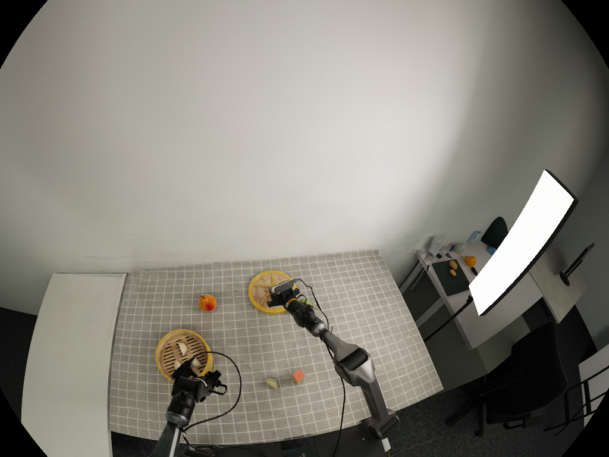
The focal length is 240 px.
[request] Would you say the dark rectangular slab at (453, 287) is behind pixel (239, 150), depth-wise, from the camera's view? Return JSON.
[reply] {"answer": true}
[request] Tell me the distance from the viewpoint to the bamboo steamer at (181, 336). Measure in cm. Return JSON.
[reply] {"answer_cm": 78.6}
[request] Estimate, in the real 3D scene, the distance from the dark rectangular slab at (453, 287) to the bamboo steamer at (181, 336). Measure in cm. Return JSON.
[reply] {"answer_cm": 143.1}
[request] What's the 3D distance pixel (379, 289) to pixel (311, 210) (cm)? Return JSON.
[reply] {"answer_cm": 53.7}
